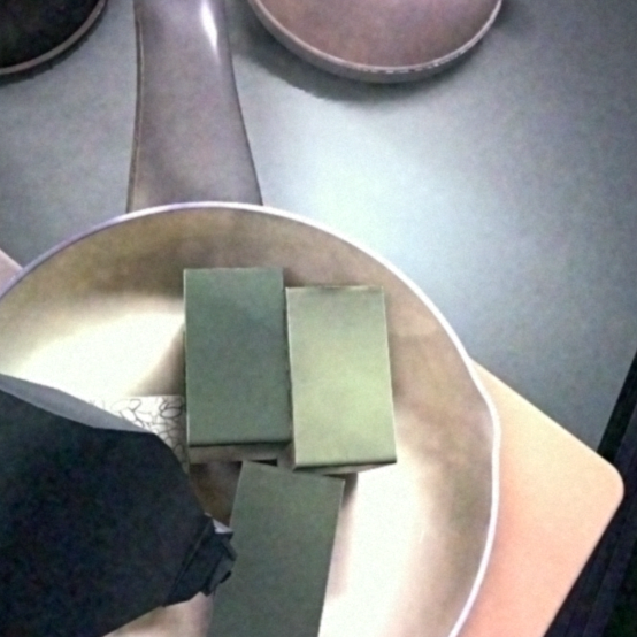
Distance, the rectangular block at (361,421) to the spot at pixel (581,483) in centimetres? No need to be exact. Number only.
8
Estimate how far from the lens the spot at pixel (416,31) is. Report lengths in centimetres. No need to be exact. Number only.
33
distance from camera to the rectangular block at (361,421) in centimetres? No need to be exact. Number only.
16
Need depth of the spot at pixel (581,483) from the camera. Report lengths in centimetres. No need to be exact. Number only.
21
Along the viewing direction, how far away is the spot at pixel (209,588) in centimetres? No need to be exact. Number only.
11
